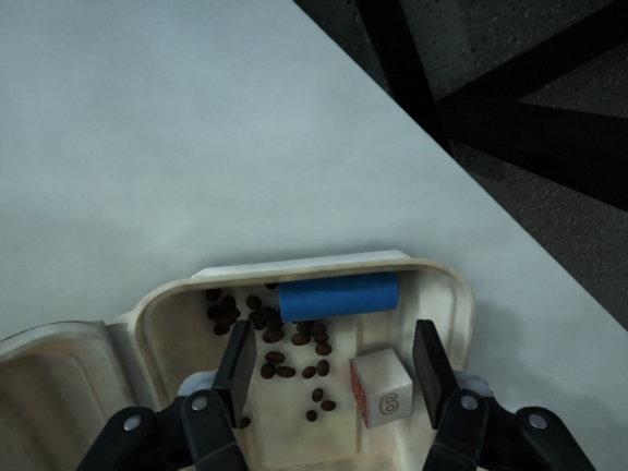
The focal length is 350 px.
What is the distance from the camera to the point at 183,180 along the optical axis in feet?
0.561

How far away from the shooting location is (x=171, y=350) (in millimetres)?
173

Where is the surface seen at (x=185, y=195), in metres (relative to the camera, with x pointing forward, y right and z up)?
(0.174, -0.062, 0.019)

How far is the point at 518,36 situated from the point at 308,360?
0.963 metres

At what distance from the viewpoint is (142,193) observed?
6.76 inches

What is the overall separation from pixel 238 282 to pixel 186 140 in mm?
70

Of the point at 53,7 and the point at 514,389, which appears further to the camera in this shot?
the point at 514,389

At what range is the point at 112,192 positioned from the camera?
0.170m

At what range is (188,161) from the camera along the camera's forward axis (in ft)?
0.549

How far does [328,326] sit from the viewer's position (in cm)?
21.1

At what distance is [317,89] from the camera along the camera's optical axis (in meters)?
0.158

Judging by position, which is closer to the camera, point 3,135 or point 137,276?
point 3,135

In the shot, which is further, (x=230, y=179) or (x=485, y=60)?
(x=485, y=60)

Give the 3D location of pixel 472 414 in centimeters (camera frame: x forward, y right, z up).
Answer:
(10.4, 4.8, -5.4)

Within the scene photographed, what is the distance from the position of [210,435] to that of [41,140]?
0.471 feet

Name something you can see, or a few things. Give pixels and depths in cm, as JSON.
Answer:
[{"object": "wooden cube", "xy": [369, 383], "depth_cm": 20.5}]

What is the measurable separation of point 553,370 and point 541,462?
0.688 feet

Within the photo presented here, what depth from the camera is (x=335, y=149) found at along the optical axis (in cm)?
17.1
